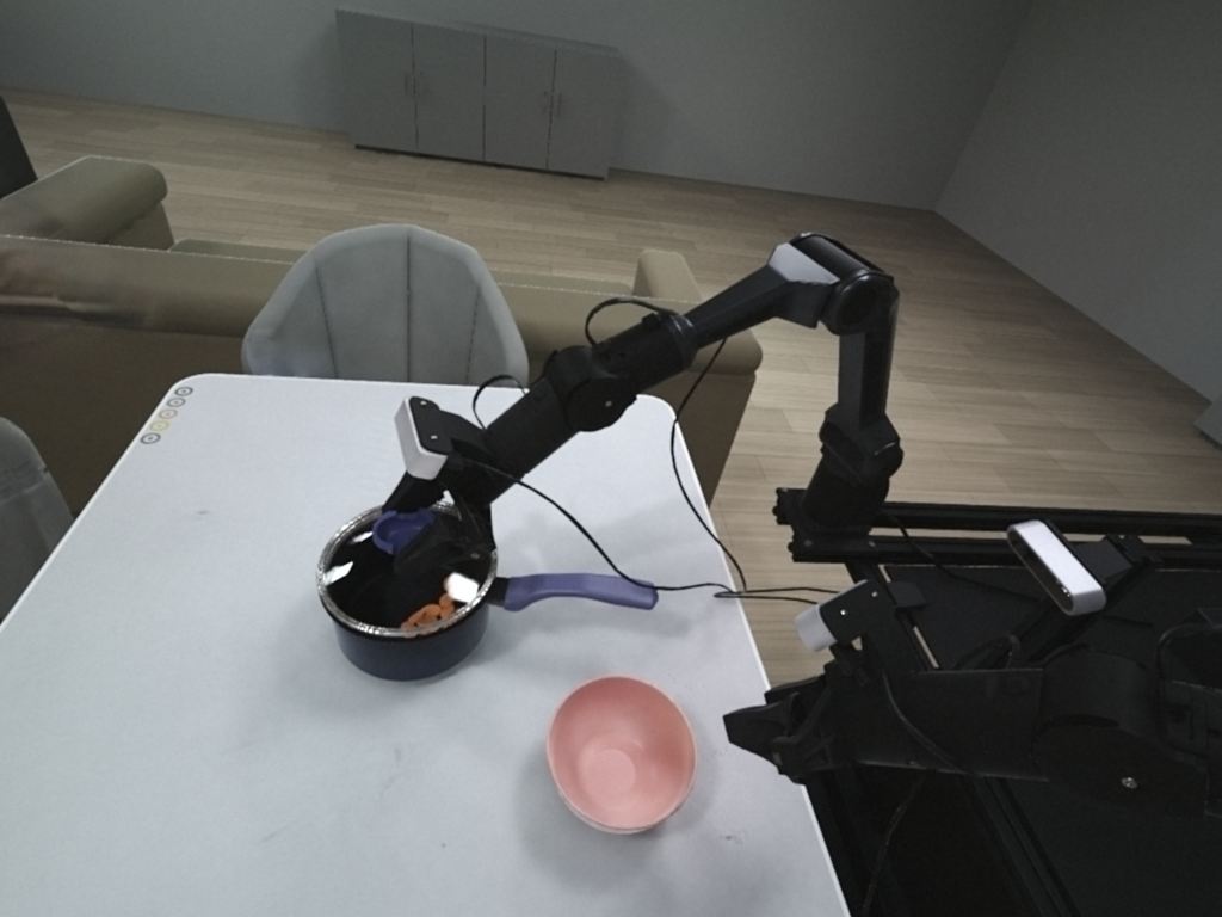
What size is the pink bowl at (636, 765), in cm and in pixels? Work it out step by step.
Physical size ≈ 12.8 cm
Edges: (556, 785), (687, 720)
Apparent size = √((687 − 556)² + (785 − 720)²) = 146 px
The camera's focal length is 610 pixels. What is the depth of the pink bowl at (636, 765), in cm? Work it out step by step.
Depth = focal length × physical size ÷ apparent size = 610 × 12.8 ÷ 146 = 53.5 cm
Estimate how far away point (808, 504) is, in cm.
84.1
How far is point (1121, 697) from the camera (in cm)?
29.6
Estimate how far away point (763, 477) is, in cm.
213.9
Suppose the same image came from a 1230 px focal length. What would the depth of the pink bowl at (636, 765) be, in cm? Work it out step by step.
Depth = focal length × physical size ÷ apparent size = 1230 × 12.8 ÷ 146 = 107.8 cm
